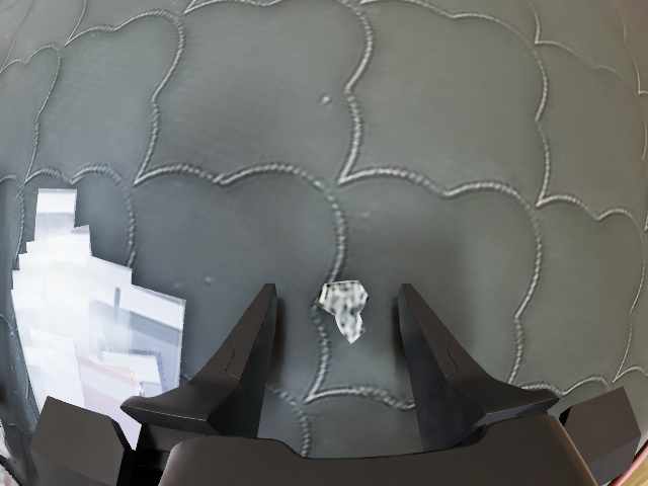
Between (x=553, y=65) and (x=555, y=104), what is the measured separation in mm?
32

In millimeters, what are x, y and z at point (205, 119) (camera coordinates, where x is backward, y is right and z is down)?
(-159, -66, -68)

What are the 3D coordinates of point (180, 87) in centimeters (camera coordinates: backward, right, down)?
(-16.0, -8.5, -9.2)

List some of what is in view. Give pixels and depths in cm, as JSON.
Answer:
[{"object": "small crumpled scrap", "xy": [342, 296], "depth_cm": 14.7}, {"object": "plastic sleeve", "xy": [59, 381], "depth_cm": 15.0}]

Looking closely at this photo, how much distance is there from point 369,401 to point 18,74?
38.4 cm

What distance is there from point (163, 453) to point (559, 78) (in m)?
0.28

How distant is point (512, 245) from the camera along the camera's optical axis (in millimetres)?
152

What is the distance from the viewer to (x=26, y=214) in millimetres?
163

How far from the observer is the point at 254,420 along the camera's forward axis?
0.345ft

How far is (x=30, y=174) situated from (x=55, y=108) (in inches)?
2.07

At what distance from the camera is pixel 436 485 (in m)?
0.02

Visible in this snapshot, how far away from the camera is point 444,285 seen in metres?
0.15

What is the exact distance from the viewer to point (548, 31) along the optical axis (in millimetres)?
148

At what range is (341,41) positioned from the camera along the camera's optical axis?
15.5 centimetres

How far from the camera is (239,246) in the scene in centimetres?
15.9
